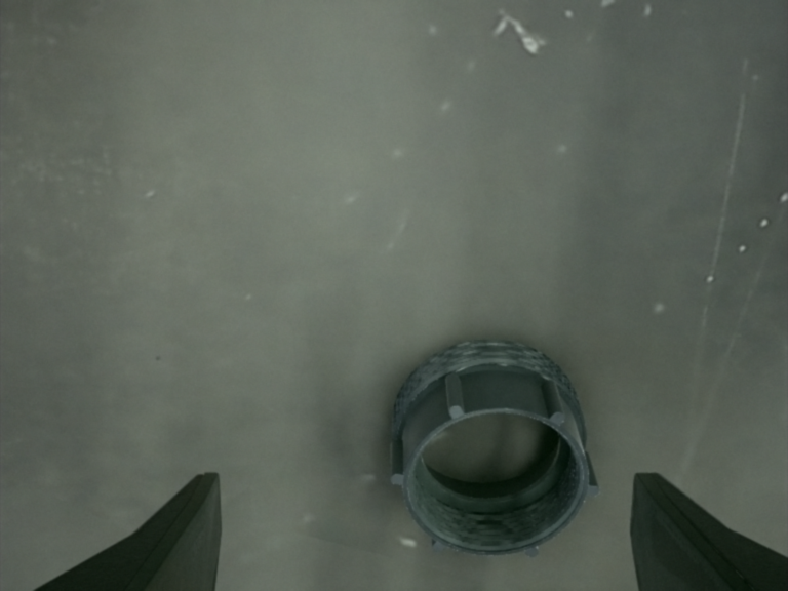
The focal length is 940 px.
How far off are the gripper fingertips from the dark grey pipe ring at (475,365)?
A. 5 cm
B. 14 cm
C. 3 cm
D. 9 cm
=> D
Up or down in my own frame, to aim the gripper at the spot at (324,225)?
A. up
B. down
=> A
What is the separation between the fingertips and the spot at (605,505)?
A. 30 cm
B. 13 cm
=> B
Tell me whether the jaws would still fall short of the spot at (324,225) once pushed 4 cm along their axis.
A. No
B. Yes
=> B
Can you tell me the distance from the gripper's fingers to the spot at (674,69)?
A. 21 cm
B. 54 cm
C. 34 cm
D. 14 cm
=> D
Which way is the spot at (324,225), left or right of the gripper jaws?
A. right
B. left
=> B
